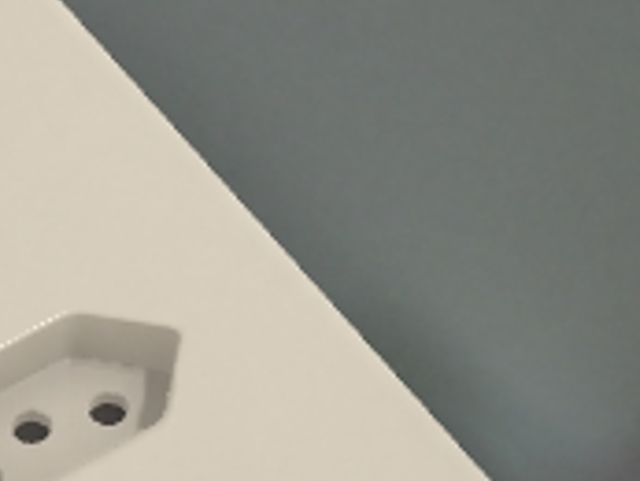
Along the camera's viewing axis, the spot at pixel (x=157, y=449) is 20 in out.
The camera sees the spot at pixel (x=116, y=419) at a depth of 21 in.
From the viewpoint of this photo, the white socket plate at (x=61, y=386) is 21 in away.
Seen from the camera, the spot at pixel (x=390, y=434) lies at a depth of 20 in.
